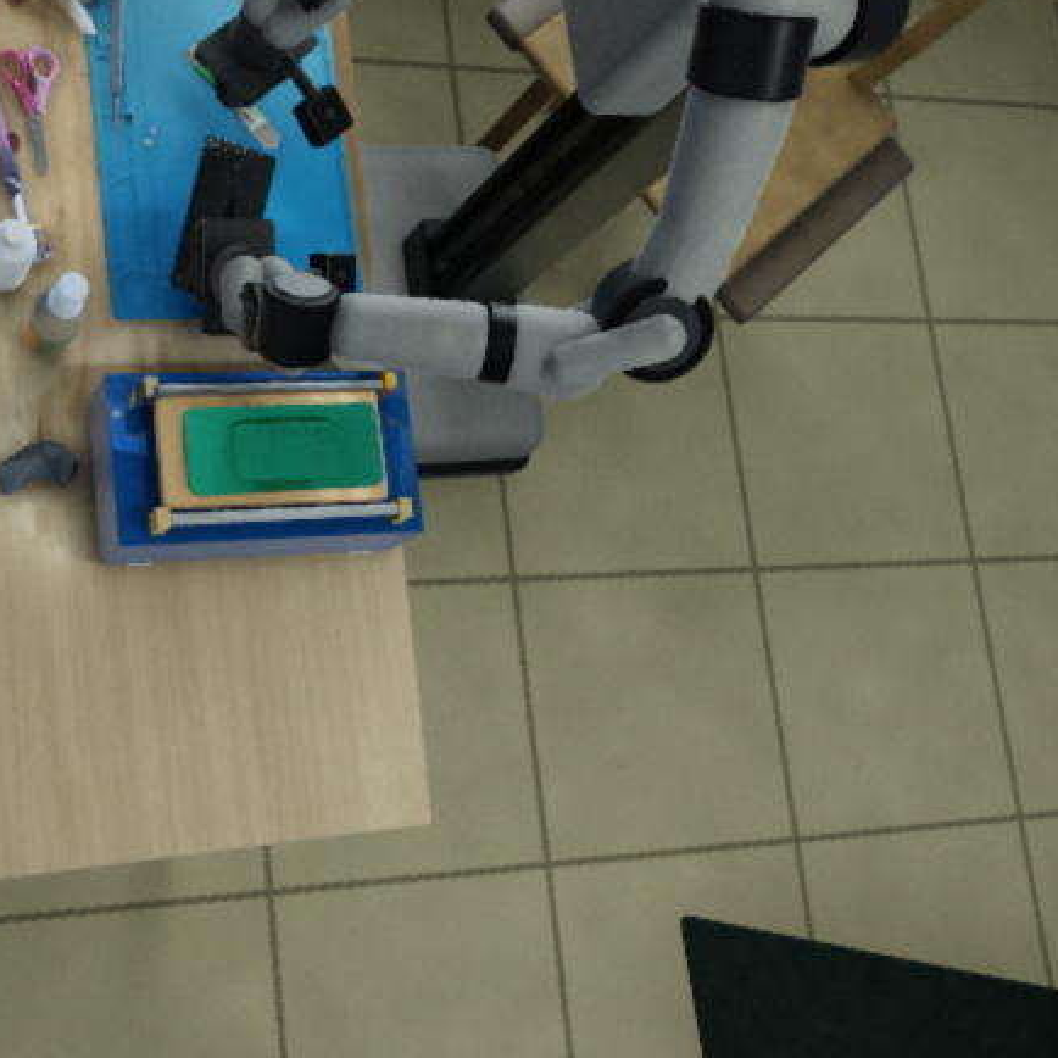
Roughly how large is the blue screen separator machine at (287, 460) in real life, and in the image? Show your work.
Physical span ≈ 28.5 cm
Endpoints: (93, 471), (414, 453)
Span in pixels = √((414 - 93)² + (471 - 453)²) = 322 px
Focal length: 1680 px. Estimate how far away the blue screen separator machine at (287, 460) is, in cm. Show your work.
Depth = focal length · physical span / span in pixels = 1680 · 28.5 / 322 = 148.7 cm
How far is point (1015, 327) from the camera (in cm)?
296.6
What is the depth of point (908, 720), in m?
2.70
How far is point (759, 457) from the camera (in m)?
2.73
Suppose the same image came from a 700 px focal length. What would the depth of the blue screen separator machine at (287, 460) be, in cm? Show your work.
Depth = focal length · physical span / span in pixels = 700 · 28.5 / 322 = 62.0 cm
